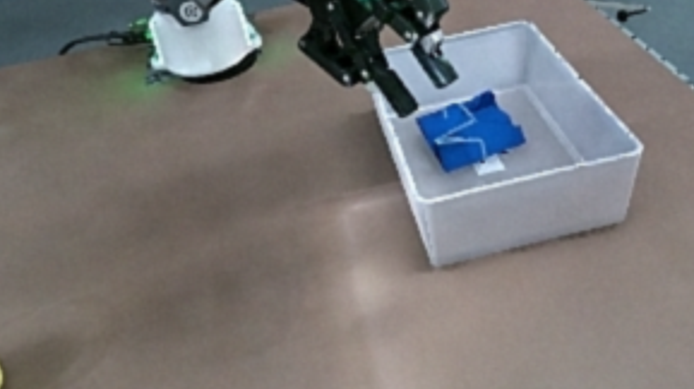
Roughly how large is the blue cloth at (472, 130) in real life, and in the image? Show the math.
Physical span ≈ 11.2 cm
Edges: (430, 147), (508, 117)
Span in pixels = √((508 - 430)² + (147 - 117)²) = 84 px
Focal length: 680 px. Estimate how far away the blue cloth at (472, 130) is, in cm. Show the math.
Depth = focal length × physical span / span in pixels = 680 × 11.2 / 84 = 90.7 cm
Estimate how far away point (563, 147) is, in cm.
86.8
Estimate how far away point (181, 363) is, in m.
0.67
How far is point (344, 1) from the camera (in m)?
0.51
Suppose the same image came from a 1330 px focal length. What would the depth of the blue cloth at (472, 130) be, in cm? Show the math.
Depth = focal length × physical span / span in pixels = 1330 × 11.2 / 84 = 177.3 cm
